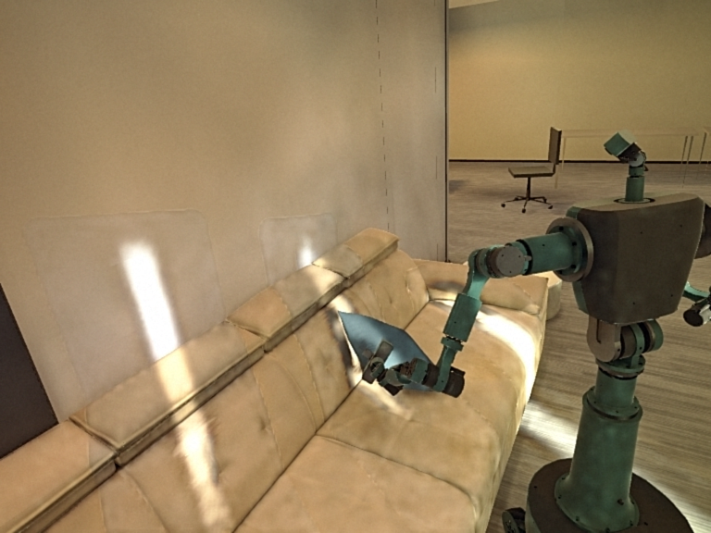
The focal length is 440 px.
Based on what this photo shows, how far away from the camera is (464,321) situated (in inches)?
43.91

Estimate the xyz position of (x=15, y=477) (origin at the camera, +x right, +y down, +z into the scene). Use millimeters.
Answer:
(-820, 508, 1068)

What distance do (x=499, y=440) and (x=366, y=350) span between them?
613 mm

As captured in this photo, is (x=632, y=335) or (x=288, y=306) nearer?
(x=632, y=335)

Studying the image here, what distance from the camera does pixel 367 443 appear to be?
1627mm

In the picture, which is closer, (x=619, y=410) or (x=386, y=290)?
(x=619, y=410)

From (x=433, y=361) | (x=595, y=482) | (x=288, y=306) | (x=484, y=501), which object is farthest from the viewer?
(x=433, y=361)

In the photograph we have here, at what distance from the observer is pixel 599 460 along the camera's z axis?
1.335 meters

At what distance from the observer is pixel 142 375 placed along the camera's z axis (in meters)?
1.405

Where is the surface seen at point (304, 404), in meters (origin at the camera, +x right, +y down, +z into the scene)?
(-0.194, 0.523, 1.675)

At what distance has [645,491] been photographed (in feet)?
4.956

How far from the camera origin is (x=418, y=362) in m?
1.112

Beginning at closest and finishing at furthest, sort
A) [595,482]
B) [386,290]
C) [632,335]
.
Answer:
[632,335]
[595,482]
[386,290]

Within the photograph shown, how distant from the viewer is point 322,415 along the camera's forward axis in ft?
5.772

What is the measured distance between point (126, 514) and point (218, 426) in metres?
0.336

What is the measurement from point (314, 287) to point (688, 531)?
1543 mm

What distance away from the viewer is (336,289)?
2.115 metres

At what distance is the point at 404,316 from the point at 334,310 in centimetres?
51.1

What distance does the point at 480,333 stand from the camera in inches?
88.00

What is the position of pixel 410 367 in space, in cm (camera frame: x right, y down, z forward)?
(14.1, 25.9, 113.2)

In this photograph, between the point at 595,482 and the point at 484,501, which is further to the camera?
the point at 484,501

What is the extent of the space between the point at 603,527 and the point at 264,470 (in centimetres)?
109.2

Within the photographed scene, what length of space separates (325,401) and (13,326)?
3.507 feet
